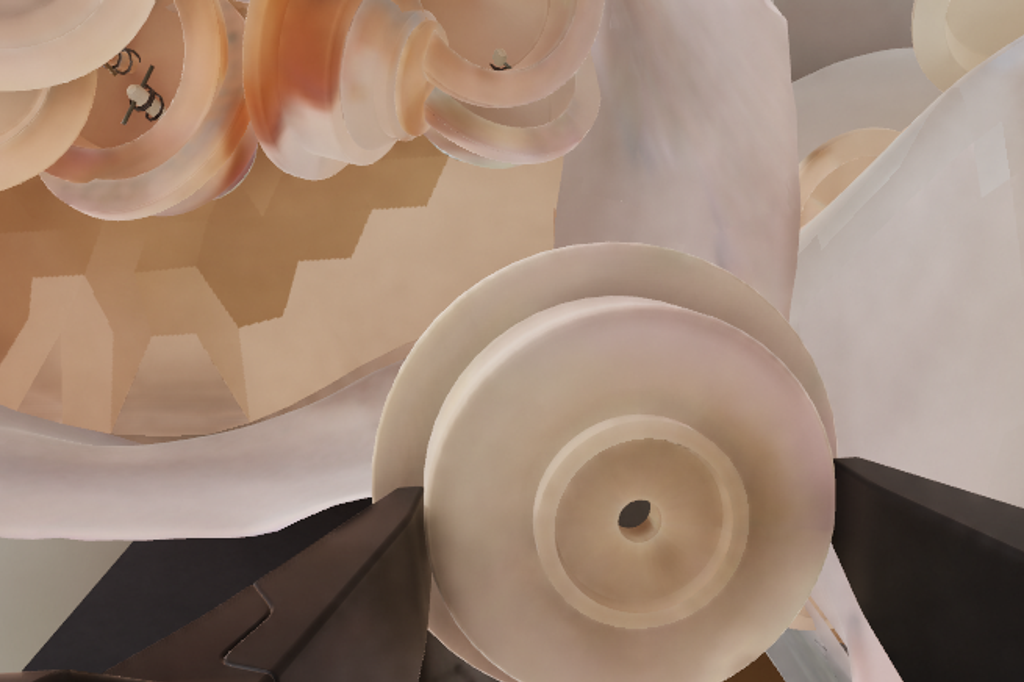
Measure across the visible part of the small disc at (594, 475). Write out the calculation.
Real size ≈ 6.4 cm
Opposite edges: (372, 475), (834, 475)
Apparent size = 834 - 372 = 462 px
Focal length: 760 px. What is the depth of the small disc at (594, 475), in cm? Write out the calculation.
Depth = focal length × real size / apparent size = 760 × 6.4 / 462 = 10.5 cm
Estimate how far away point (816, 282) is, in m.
0.29
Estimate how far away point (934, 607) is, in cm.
8.2
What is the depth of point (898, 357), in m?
0.26
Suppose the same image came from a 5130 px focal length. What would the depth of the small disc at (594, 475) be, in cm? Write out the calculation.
Depth = focal length × real size / apparent size = 5130 × 6.4 / 462 = 71.1 cm
